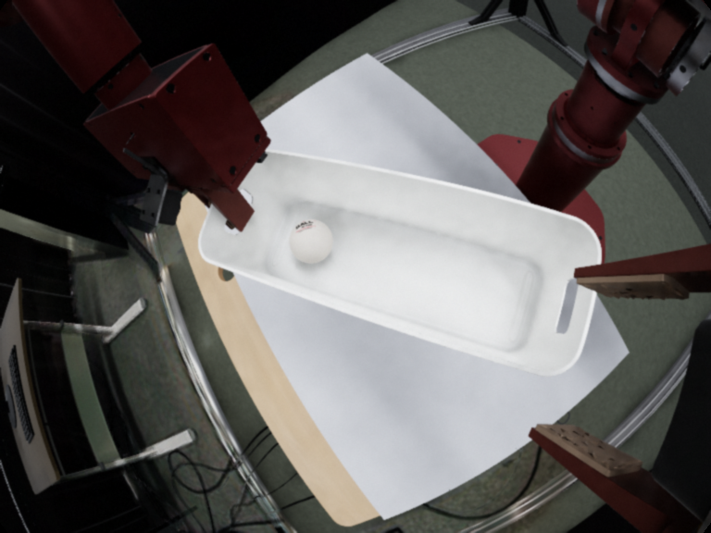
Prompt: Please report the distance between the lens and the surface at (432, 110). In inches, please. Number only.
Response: 20.0

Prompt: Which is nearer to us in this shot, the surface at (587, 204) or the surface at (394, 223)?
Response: surface at (394, 223)

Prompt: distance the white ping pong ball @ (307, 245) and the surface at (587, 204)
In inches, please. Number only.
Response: 37.1

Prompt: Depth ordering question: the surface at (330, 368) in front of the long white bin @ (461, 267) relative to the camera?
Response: no

